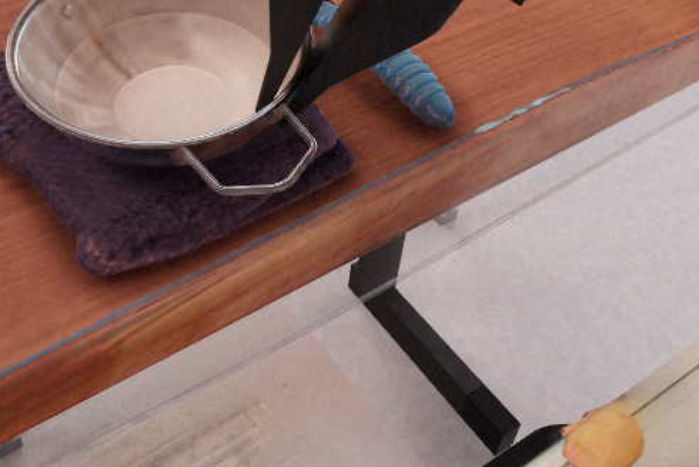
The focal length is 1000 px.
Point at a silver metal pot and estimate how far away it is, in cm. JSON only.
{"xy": [154, 70], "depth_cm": 36.1}
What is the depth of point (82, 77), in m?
0.35
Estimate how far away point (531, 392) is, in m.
1.19
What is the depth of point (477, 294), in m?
1.27
